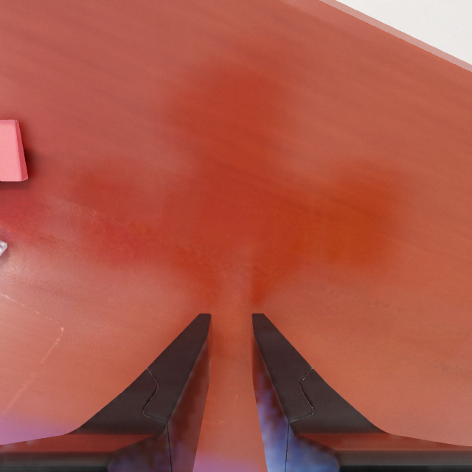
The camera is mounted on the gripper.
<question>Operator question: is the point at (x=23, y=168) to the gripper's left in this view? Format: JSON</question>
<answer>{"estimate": true}</answer>
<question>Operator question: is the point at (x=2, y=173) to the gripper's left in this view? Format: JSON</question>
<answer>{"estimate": true}</answer>
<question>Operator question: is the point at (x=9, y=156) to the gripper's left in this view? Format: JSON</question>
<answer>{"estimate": true}</answer>
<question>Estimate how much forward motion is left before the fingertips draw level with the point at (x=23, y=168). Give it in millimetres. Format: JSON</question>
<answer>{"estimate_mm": 7}</answer>
